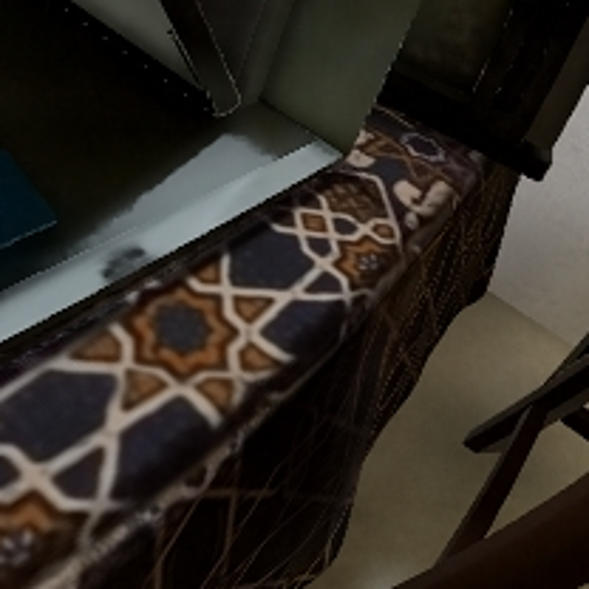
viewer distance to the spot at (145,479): 6.1 in.
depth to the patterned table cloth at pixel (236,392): 7.3 in.
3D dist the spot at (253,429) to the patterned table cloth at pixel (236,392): 0.5 in.
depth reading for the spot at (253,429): 7.1 in.
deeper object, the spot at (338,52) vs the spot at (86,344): The spot at (338,52).
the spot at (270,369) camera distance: 7.7 in.
